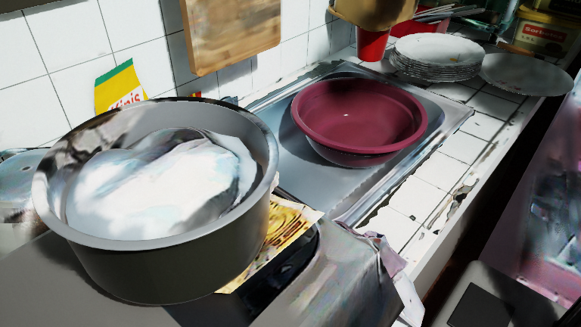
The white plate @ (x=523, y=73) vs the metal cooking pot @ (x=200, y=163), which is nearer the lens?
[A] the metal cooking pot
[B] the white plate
A

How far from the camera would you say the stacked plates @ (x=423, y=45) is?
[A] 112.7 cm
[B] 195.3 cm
A

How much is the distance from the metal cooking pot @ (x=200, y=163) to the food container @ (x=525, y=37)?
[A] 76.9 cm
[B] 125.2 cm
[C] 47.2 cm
B

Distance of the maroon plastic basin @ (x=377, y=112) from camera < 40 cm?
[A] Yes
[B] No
B

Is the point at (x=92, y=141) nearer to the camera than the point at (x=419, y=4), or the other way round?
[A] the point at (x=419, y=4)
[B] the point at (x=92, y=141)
B

